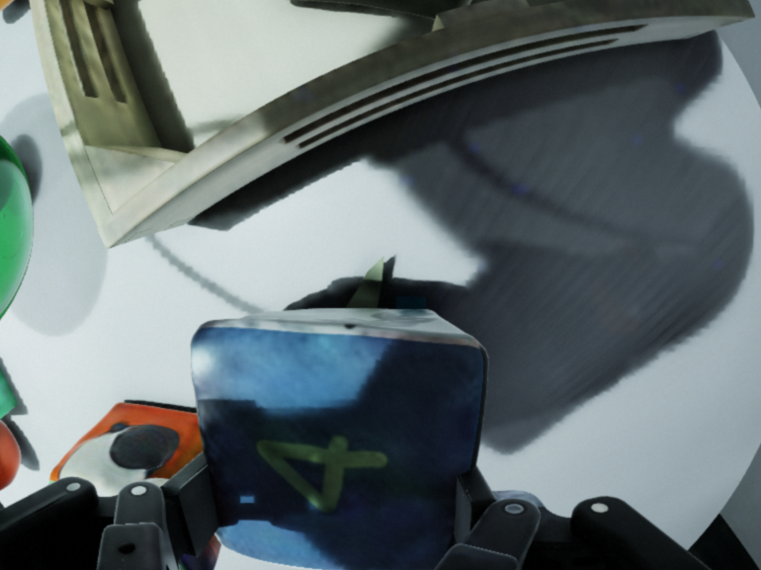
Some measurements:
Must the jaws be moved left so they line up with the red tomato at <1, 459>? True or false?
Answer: true
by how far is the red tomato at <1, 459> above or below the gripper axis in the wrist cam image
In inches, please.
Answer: That's 3.1 inches down, gripper frame.
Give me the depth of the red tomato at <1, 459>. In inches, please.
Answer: 7.2 inches.
